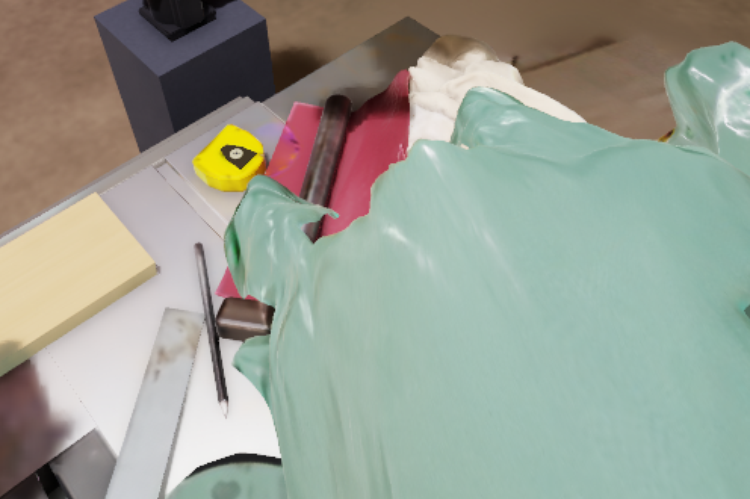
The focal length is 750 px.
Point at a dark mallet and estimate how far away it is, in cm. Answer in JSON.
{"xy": [325, 138], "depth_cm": 67.1}
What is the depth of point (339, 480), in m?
0.375
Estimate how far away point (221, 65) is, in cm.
83.0
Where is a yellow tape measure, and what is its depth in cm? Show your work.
Pixel: (238, 150)
Opposite edges: (208, 185), (255, 139)
Span in pixels = sqrt((255 - 208)^2 + (185 - 139)^2) = 66 px
Actual span ≈ 6.0 cm
Depth = focal length * actual span / span in pixels = 750 * 6.0 / 66 = 68.2 cm
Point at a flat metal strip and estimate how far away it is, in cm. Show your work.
Pixel: (132, 477)
Opposite edges: (116, 460), (163, 475)
Span in pixels = sqrt((163 - 116)^2 + (475 - 460)^2) = 49 px
Actual span ≈ 3.4 cm
Depth = focal length * actual span / span in pixels = 750 * 3.4 / 49 = 52.0 cm
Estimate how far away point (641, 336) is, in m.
0.315
